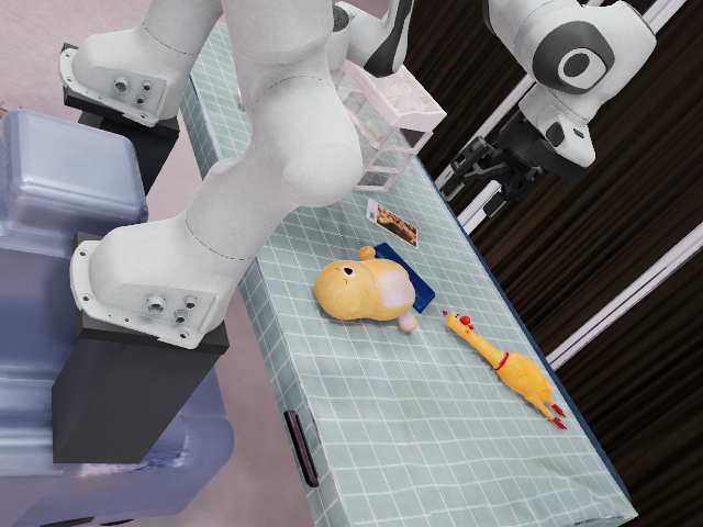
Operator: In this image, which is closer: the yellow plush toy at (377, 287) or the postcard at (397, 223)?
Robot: the yellow plush toy
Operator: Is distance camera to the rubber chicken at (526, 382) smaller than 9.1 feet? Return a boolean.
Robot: true
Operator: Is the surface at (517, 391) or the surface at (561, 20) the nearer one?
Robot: the surface at (561, 20)
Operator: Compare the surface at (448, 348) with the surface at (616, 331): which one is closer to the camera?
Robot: the surface at (448, 348)
